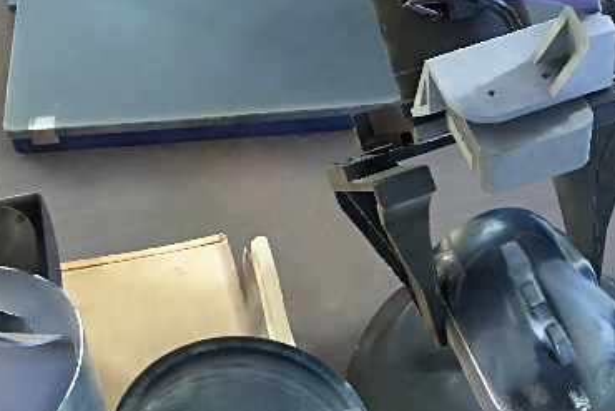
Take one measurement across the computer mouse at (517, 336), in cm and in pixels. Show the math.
Actual size ≈ 6.5 cm
Edge pixels: (460, 365), (605, 293)
Apparent size = √((605 - 460)² + (365 - 293)²) = 162 px
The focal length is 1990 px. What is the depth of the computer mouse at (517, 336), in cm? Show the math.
Depth = focal length × actual size / apparent size = 1990 × 6.5 / 162 = 79.8 cm
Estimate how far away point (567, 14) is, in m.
0.67
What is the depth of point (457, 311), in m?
0.80
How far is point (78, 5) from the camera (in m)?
1.05
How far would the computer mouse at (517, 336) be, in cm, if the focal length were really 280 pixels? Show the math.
Depth = focal length × actual size / apparent size = 280 × 6.5 / 162 = 11.2 cm
